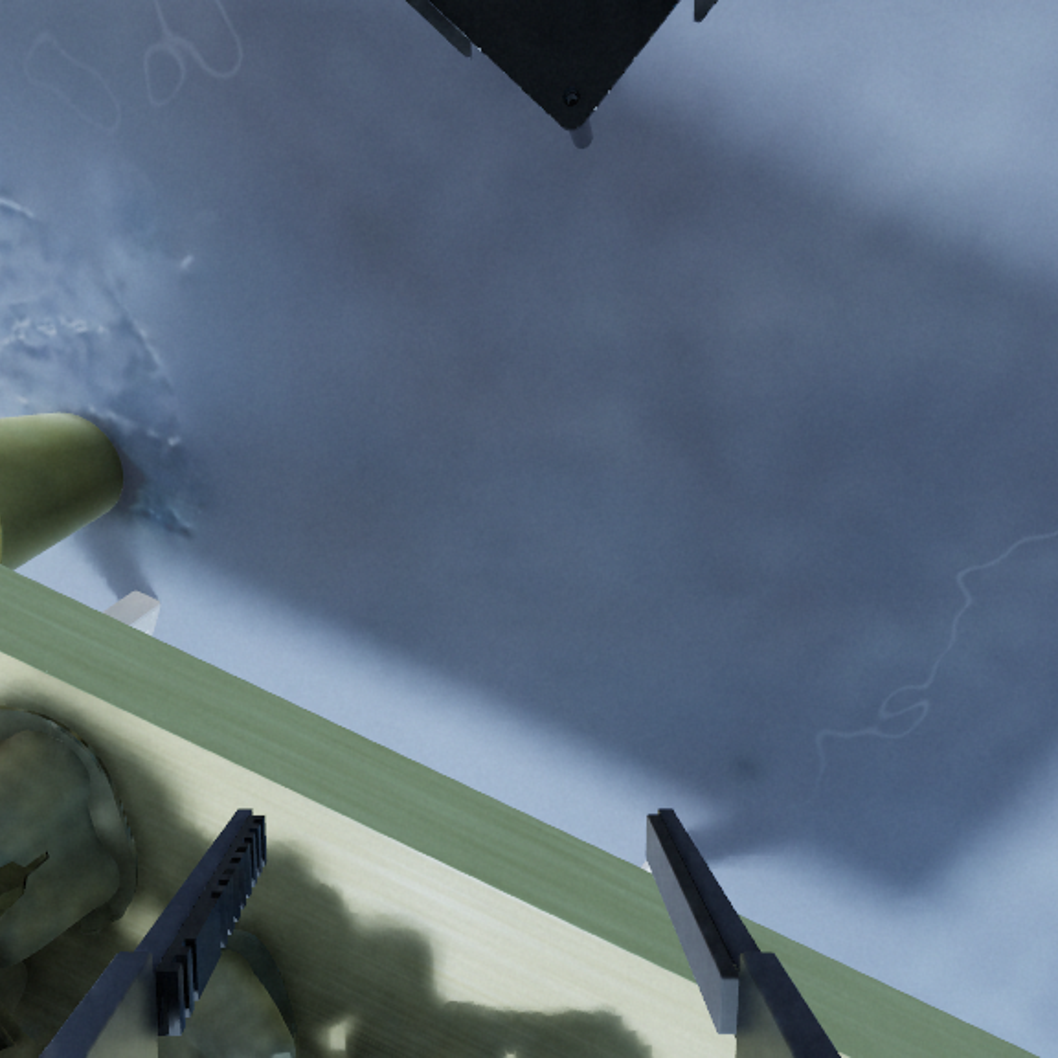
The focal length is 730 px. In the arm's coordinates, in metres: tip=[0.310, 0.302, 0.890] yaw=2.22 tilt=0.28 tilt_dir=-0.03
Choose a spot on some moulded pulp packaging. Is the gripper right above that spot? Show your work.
Moulded pulp packaging: pixel (30, 785)
Going straight down, the gripper lands at: (587, 376)
Error right in the image ≈ -0.174 m
Error up in the image ≈ -0.054 m
Image right, in the arm's axes = (cos(yaw), sin(yaw)) = (cos(2.22), sin(2.22)) = (-0.605, 0.797)
Image up, in the arm's axes = (-sin(yaw), cos(yaw)) = (-0.797, -0.605)
Move = error right * image right + error up * image up = -0.174 * (-0.605, 0.797) + (-0.054) * (-0.797, -0.605) = (0.148, -0.106) m
New position = tip + move = (0.310, 0.302) + (0.148, -0.106) = (0.458, 0.196) m
Distance to move = sqrt(0.148^2 + (-0.106)^2) = 0.182 m
Lined up (within 0.02 m)? 0.182 >= 0.02, so no
